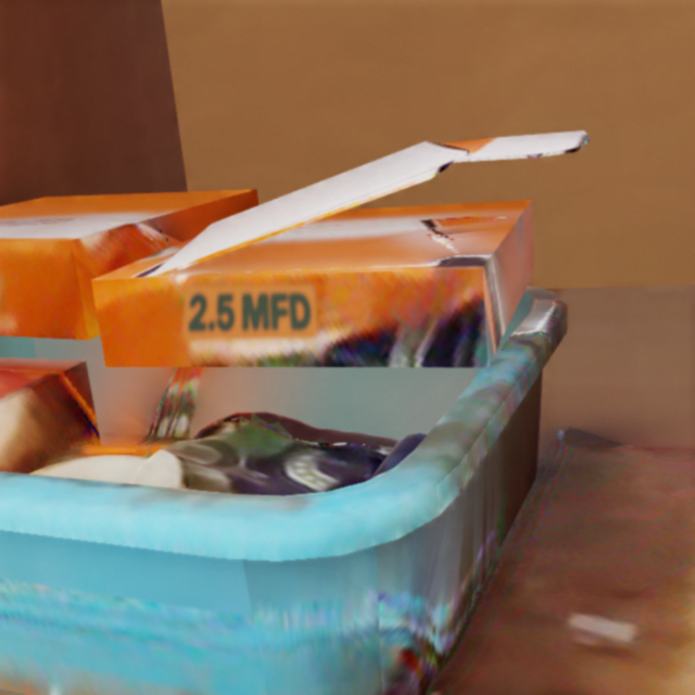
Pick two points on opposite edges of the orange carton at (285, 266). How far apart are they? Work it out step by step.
Real span ≈ 13.3 cm
Endpoints: (91, 280), (534, 249)
Span in pixels = √((534 - 91)² + (280 - 249)²) = 444 px
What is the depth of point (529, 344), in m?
0.242
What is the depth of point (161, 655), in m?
0.189
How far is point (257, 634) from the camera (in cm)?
17.7
